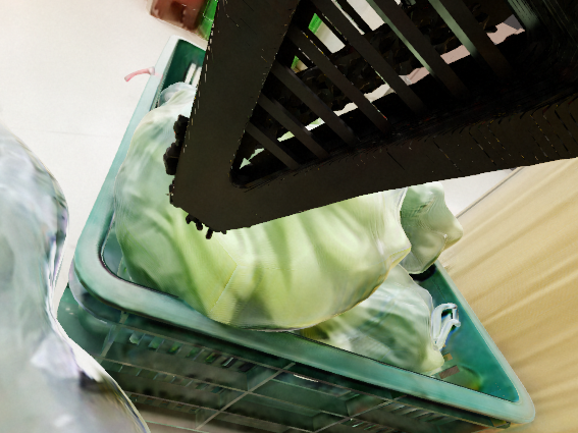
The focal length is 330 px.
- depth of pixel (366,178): 64 millimeters
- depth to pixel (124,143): 258 millimeters
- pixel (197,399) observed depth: 252 millimeters
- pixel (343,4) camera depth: 94 millimeters
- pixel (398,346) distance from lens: 300 millimeters
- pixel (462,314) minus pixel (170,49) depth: -98 millimeters
